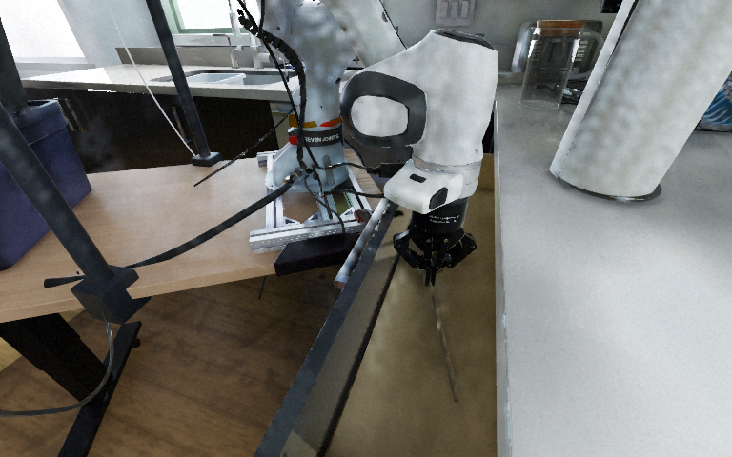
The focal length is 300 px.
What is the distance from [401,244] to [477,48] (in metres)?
0.262

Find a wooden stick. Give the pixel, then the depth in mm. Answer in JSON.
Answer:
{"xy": [441, 336], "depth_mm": 405}

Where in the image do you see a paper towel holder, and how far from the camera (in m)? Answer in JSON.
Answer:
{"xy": [636, 198], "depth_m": 0.434}

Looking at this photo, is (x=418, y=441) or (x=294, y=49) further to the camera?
(x=294, y=49)

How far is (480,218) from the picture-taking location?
2.371ft

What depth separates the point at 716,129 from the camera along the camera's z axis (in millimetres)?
664

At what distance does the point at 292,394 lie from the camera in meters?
0.272

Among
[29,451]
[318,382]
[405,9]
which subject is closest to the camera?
[318,382]

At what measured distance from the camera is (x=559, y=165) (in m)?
0.491

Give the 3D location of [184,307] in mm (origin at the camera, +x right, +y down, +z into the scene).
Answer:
(-889, 390, 1483)

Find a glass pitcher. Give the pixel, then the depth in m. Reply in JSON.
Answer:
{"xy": [545, 60], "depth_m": 0.788}

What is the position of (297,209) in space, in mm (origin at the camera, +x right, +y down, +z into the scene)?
(-174, -47, 774)

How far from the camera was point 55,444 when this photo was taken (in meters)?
1.014

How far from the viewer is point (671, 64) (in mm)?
344

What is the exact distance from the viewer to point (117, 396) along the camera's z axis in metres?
1.138

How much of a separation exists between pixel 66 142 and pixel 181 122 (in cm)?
74.8

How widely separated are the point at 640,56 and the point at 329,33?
48.1cm

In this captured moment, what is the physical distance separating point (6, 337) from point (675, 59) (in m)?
1.496

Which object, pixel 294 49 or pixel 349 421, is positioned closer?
pixel 349 421

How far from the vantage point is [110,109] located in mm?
1565
